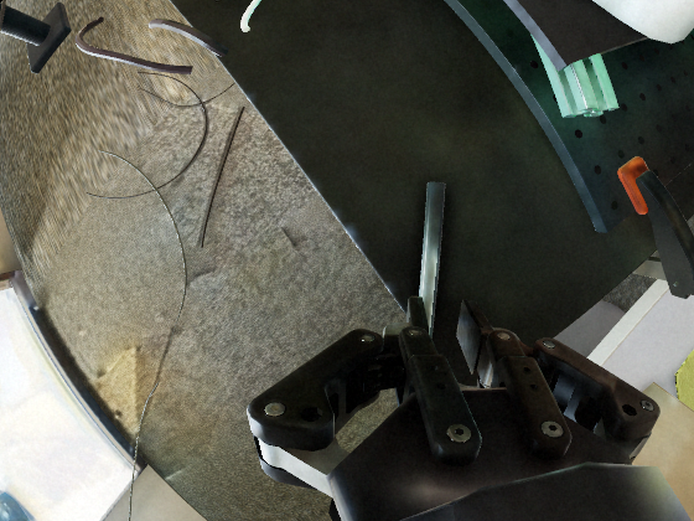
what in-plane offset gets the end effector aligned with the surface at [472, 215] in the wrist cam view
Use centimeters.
2.3 cm to the right, then 4.7 cm up
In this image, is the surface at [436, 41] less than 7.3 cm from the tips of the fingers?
no
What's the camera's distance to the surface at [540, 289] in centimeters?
approx. 19.7 cm
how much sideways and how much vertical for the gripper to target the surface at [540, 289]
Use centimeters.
7.1 cm to the right, then 0.3 cm up
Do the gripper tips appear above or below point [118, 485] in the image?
above
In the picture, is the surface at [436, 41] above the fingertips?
yes
